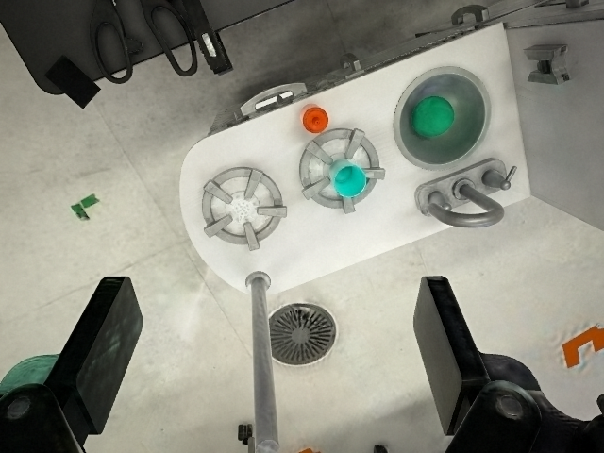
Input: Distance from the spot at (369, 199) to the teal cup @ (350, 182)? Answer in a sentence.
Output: That's roughly 6.7 cm.
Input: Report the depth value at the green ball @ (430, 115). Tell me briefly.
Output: About 70.9 cm.
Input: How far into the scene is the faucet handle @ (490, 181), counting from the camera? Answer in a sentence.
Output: It's 72.0 cm away.
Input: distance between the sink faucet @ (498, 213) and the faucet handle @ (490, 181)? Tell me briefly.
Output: 13.0 cm or so.
